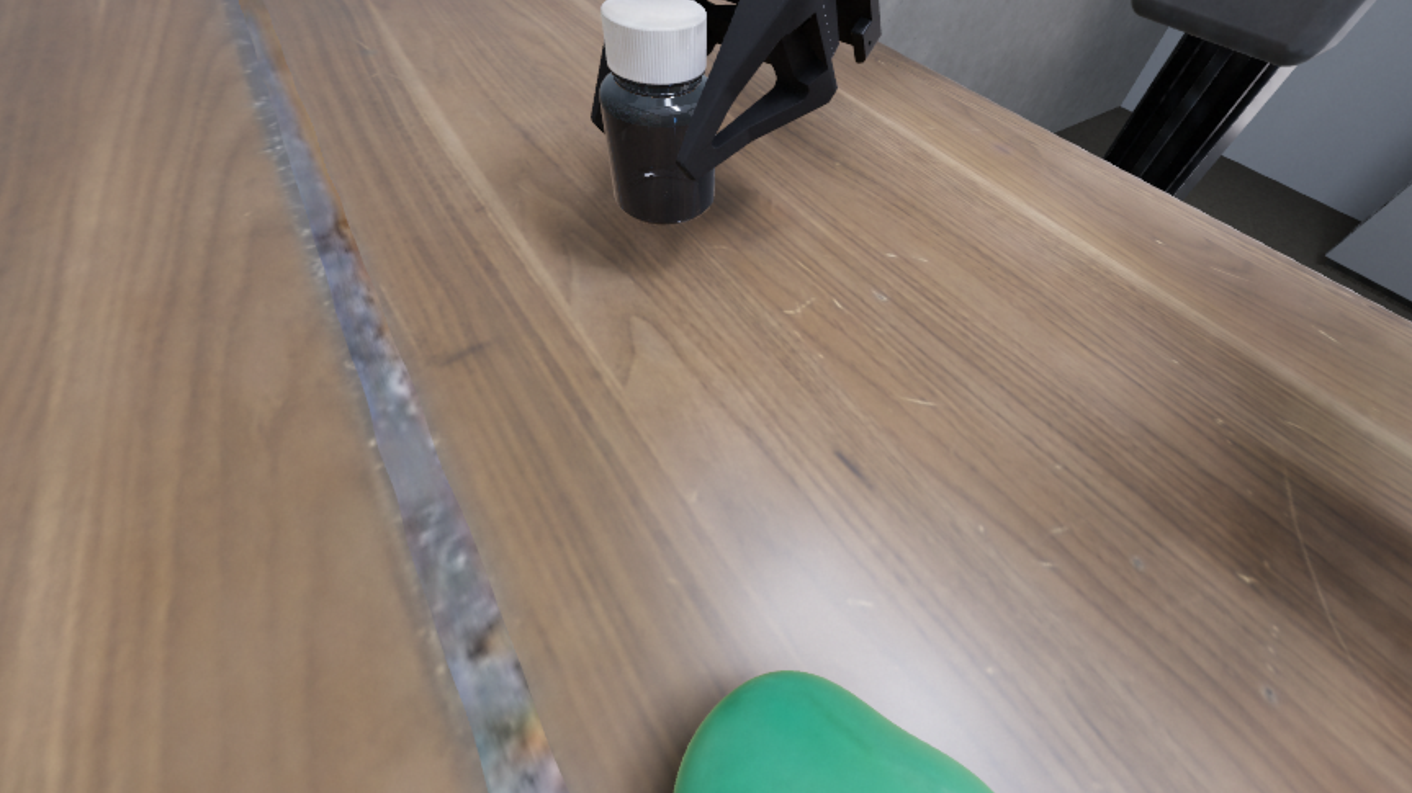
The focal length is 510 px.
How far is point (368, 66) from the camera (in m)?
0.379
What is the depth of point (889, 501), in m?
0.193
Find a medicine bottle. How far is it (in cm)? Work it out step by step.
Location: (645, 179)
Edge pixels: (652, 83), (665, 225)
Size in the image = sqrt((665 - 652)^2 + (225 - 83)^2) = 143 px
Physical size: about 5.9 cm
Distance = focal length * physical size / size in the image = 510 * 5.9 / 143 = 21.0 cm
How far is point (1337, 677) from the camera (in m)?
0.167
